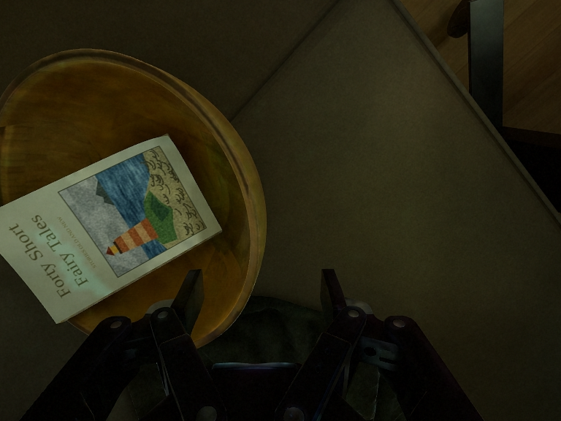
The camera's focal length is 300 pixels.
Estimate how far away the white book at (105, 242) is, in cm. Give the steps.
Real size ≈ 12.6 cm
Endpoints: (68, 175), (128, 285)
Apparent size = sqrt((128 - 68)^2 + (285 - 175)^2) = 125 px
Depth = focal length * real size / apparent size = 300 * 12.6 / 125 = 30.2 cm
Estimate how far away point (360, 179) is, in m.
0.366
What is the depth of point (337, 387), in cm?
11.7
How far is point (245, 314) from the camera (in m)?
0.429
